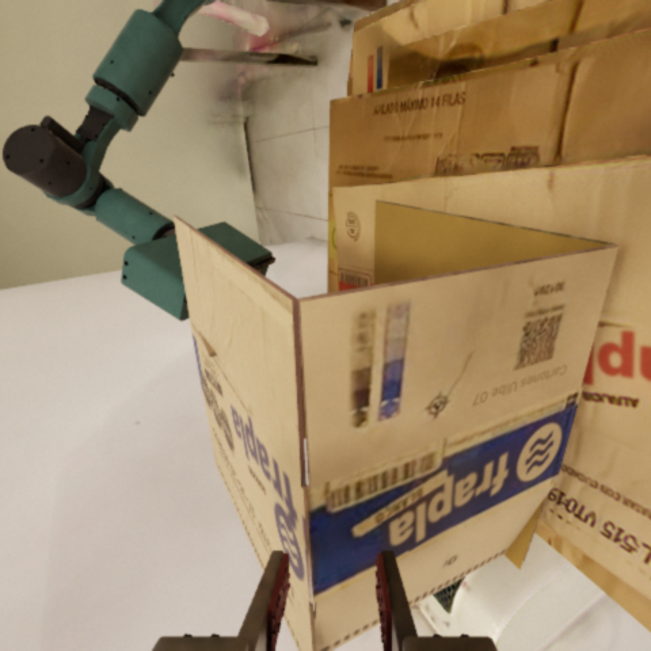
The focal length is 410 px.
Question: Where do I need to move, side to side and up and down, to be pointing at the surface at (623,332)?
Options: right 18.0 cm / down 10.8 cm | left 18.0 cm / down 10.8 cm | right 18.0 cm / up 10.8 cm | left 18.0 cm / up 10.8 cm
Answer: right 18.0 cm / up 10.8 cm

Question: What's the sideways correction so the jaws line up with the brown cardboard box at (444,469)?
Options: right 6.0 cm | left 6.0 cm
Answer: right 6.0 cm

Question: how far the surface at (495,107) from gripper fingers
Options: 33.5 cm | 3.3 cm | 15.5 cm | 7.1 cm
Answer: 33.5 cm

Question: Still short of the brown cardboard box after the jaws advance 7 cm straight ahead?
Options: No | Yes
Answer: No

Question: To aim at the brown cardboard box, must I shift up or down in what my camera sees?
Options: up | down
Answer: up

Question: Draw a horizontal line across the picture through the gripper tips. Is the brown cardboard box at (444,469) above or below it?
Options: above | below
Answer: above

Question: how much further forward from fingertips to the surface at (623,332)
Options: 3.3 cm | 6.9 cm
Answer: 6.9 cm

